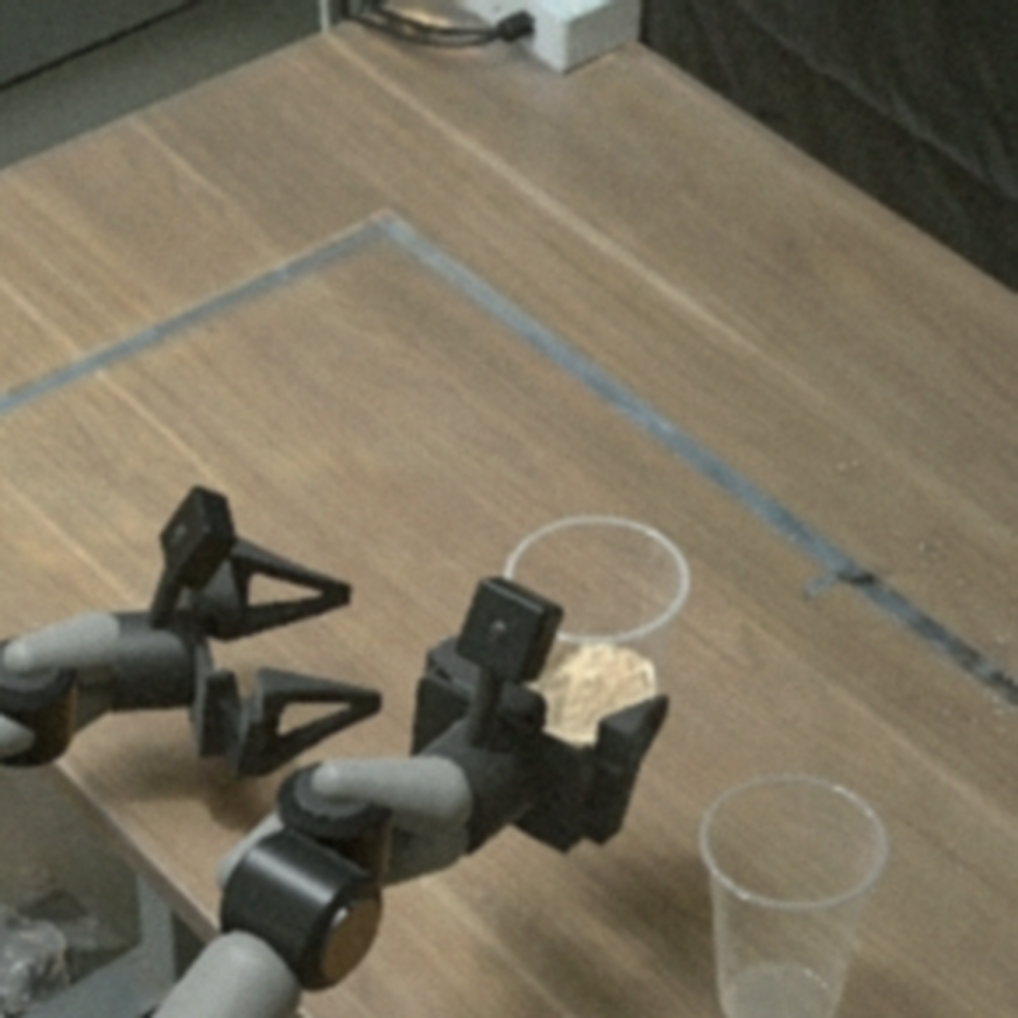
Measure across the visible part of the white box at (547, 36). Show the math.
True span ≈ 17.4 cm
Endpoints: (395, 36), (639, 36)
Span in the image = 639 − 395 = 244 px
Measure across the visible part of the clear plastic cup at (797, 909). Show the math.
True span ≈ 7.5 cm
Endpoints: (714, 909), (863, 909)
Span in the image = 863 − 714 = 149 px
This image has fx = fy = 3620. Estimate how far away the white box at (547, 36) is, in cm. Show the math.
Distance from the camera = focal length × true span ÷ span in the image = 3620 × 17.4 ÷ 244 = 258.1 cm
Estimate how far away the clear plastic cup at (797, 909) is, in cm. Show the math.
Distance from the camera = focal length × true span ÷ span in the image = 3620 × 7.5 ÷ 149 = 182.2 cm
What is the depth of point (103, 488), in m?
2.26
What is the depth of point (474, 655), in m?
1.79
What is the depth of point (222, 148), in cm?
251.7
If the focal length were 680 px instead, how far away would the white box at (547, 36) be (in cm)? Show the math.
Distance from the camera = focal length × true span ÷ span in the image = 680 × 17.4 ÷ 244 = 48.5 cm
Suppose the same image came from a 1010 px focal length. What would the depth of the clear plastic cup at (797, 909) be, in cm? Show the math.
Distance from the camera = focal length × true span ÷ span in the image = 1010 × 7.5 ÷ 149 = 50.8 cm
